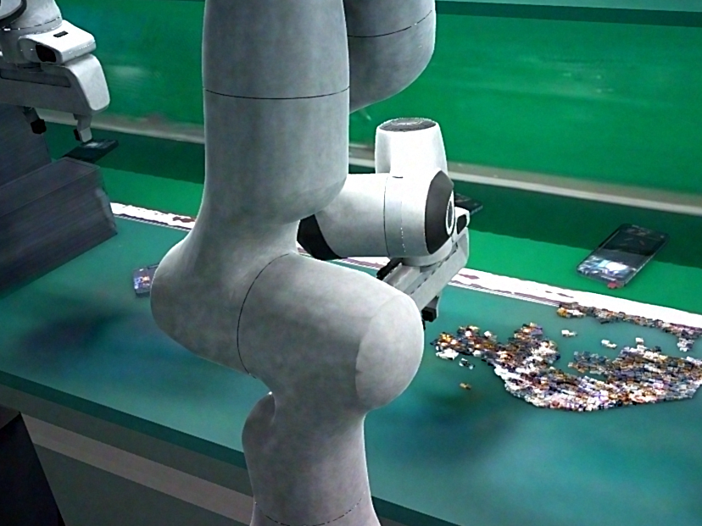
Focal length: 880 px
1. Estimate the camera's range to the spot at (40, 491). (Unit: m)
1.3 m.
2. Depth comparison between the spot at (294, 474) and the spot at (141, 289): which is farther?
The spot at (141, 289).
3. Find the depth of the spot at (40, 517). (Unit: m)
1.3 m.
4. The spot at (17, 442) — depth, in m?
1.2 m.
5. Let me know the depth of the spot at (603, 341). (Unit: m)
1.2 m.
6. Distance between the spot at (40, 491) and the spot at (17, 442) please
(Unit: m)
0.1 m.
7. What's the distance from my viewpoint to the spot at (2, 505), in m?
1.2 m.
